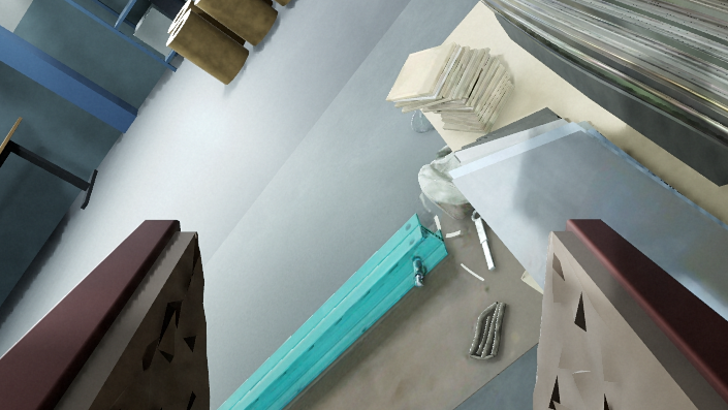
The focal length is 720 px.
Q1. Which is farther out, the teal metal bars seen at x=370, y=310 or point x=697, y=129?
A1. The teal metal bars seen at x=370, y=310.

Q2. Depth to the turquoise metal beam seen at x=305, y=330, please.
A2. 166.3cm.

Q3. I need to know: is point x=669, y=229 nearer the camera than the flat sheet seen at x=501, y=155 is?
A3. Yes.

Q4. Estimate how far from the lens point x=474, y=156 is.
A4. 48.4cm.

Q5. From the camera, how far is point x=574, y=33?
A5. 35.7cm.

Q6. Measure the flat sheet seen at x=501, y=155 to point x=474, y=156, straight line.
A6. 3.5cm.

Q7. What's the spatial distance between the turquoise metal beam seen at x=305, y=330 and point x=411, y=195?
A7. 41.5cm.

